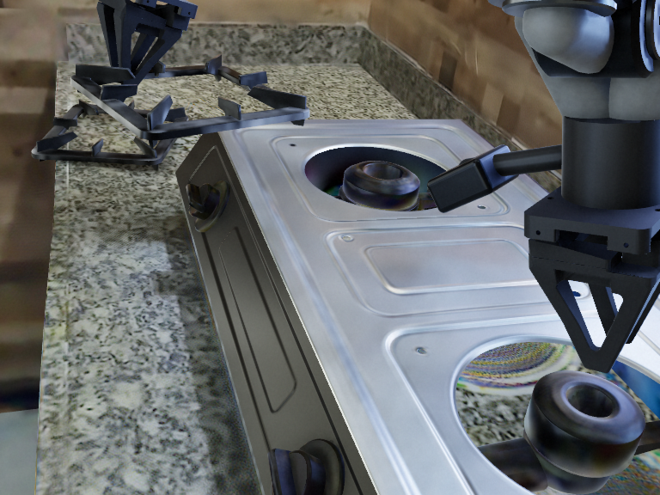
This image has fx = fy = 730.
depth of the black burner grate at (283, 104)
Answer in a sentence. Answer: Seen from the camera, the black burner grate at (283, 104) lies at a depth of 714 mm.
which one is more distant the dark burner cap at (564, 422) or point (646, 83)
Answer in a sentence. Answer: For the dark burner cap at (564, 422) versus point (646, 83), the deeper object is the dark burner cap at (564, 422).
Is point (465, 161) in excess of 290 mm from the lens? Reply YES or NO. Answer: YES.
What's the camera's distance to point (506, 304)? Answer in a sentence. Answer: In camera coordinates, point (506, 304) has a depth of 563 mm.
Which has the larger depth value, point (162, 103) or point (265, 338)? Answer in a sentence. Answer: Depth comparison of point (162, 103) and point (265, 338): the farther is point (162, 103).
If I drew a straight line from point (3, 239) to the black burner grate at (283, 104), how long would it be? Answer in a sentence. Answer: A straight line from point (3, 239) to the black burner grate at (283, 104) would be 1018 mm long.
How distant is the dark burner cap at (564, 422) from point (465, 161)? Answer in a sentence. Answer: The distance of point (465, 161) from the dark burner cap at (564, 422) is about 168 mm.
